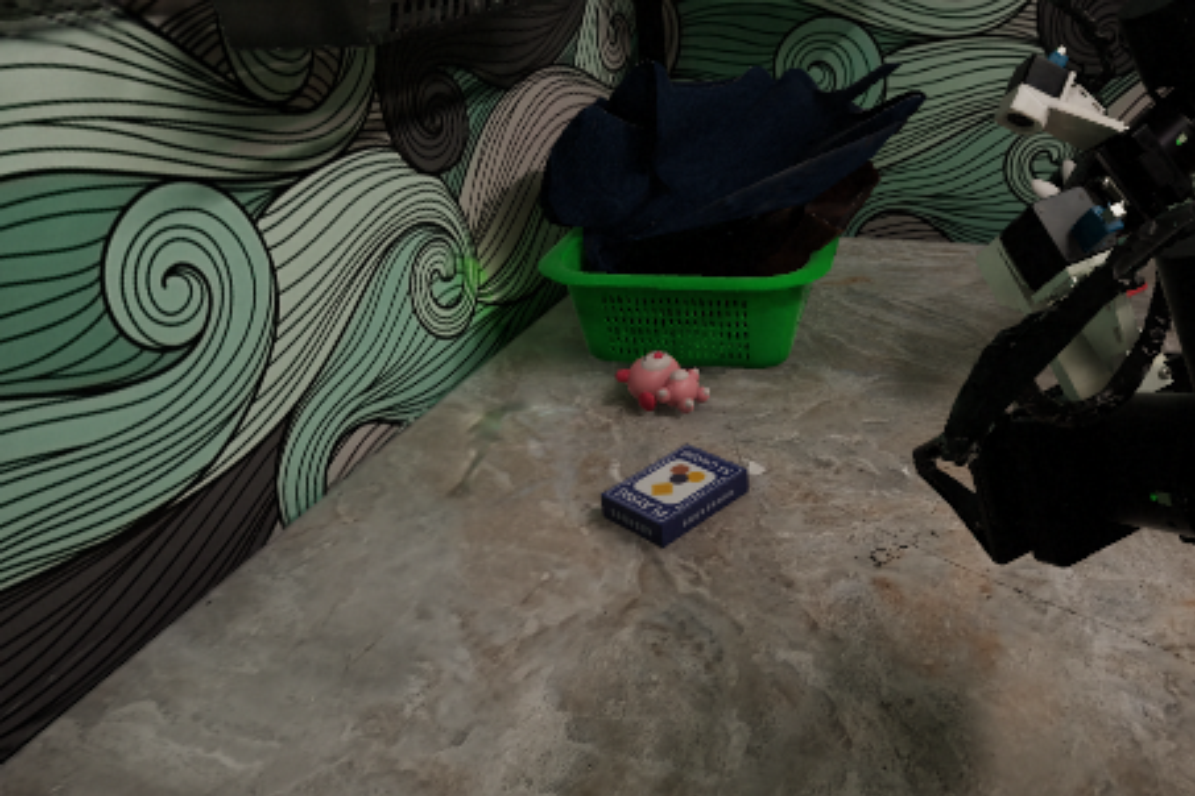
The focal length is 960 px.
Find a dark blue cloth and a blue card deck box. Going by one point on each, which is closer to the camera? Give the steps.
Dark blue cloth: at (626, 151), depth ≈ 90.1 cm
Blue card deck box: at (663, 507), depth ≈ 65.4 cm
Comparison: 65.4 < 90.1
Closer: blue card deck box
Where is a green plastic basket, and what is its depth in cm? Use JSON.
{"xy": [763, 341], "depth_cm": 85.1}
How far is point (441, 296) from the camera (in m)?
0.913
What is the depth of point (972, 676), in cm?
52.7
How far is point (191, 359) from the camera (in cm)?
65.1
